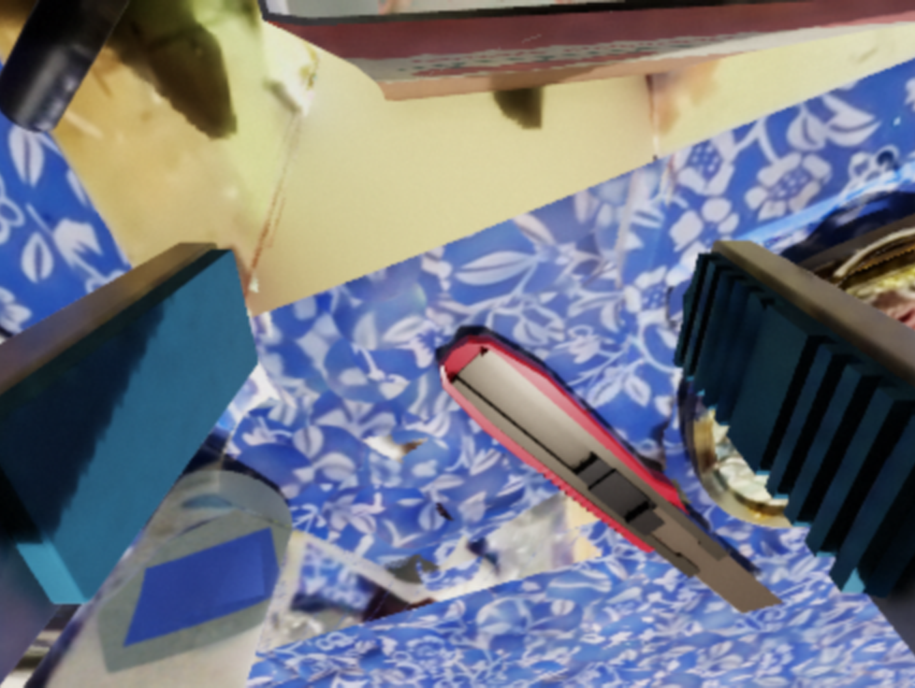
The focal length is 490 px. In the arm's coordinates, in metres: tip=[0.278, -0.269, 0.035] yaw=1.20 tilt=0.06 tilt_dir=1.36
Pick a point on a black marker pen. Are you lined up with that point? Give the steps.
Black marker pen: at (48, 52)
Spot straight below the gripper: (449, 205)
Gap right in the picture ≈ -0.096 m
Gap up in the picture ≈ 0.041 m
Picture right, in the arm's axes = (cos(yaw), sin(yaw)) = (cos(1.20), sin(1.20)) = (0.362, 0.932)
Picture up, in the arm's axes = (-sin(yaw), cos(yaw)) = (-0.932, 0.362)
Move = gap right × picture right + gap up × picture up = -0.096 × (0.362, 0.932) + 0.041 × (-0.932, 0.362) = (-0.073, -0.075) m
Goal = tip + move = (0.278, -0.269) + (-0.073, -0.075) = (0.205, -0.344) m
Distance to move = √((-0.073)² + (-0.075)²) = 0.105 m
Lined up (within 0.02 m)? 0.105 ≥ 0.02, so no
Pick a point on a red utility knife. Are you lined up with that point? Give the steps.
Red utility knife: at (507, 396)
Spot straight below the gripper: (449, 205)
Gap right in the picture ≈ 0.020 m
Gap up in the picture ≈ -0.069 m
Picture right, in the arm's axes = (cos(yaw), sin(yaw)) = (cos(1.20), sin(1.20)) = (0.362, 0.932)
Picture up, in the arm's axes = (-sin(yaw), cos(yaw)) = (-0.932, 0.362)
Move = gap right × picture right + gap up × picture up = 0.020 × (0.362, 0.932) + (-0.069) × (-0.932, 0.362) = (0.072, -0.006) m
Goal = tip + move = (0.278, -0.269) + (0.072, -0.006) = (0.350, -0.275) m
Distance to move = √(0.072² + (-0.006)²) = 0.072 m
Lined up (within 0.02 m)? 0.072 ≥ 0.02, so no
